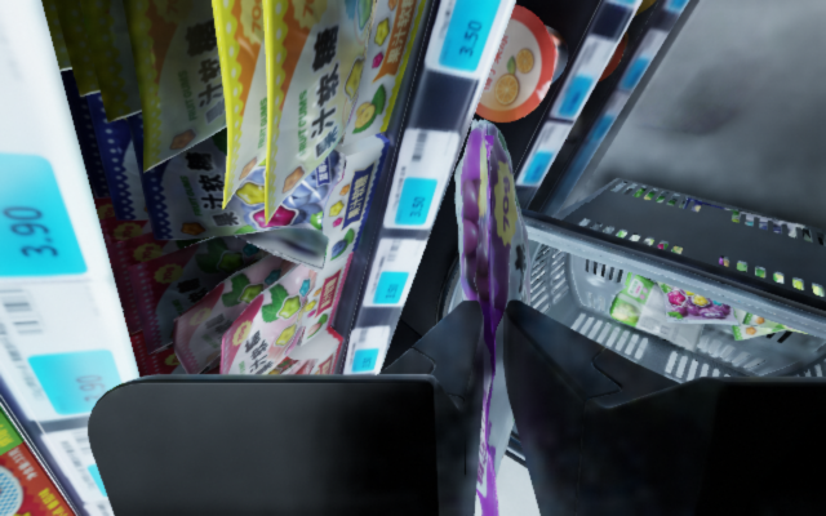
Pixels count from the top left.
Where's the yellow-edged candy packet @ x=306, y=99 relative to the claw, left or right? left
Where's the pink candy packet @ x=261, y=321 relative to the claw, left or right? left
How far forward until the jaws are level with the pink candy packet @ x=261, y=321? Use inches. 6
Approach-axis distance from fingertips to the yellow-edged candy packet @ x=306, y=99, please. Use inches. 3
